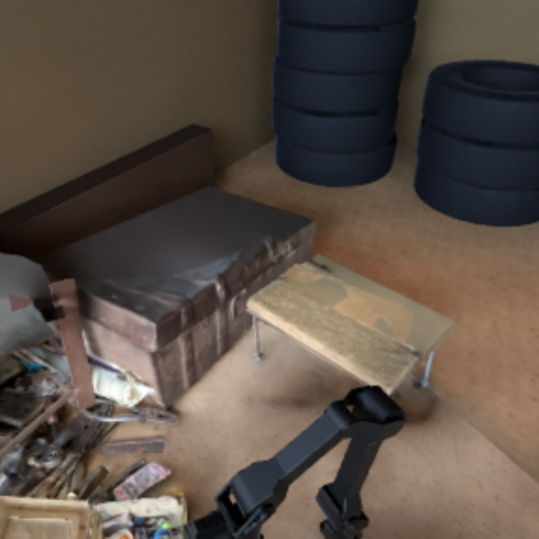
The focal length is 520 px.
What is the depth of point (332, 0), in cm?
194.3
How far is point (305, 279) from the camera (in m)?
1.430
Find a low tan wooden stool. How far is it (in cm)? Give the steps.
Position in the image: (365, 350)
Edge pixels: (249, 297), (439, 346)
Apparent size = √((439 - 249)² + (346 - 297)²) = 196 px
True size ≈ 47.8 cm
Distance = focal length × true size / apparent size = 520 × 47.8 / 196 = 126.8 cm
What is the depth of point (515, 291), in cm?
173.4
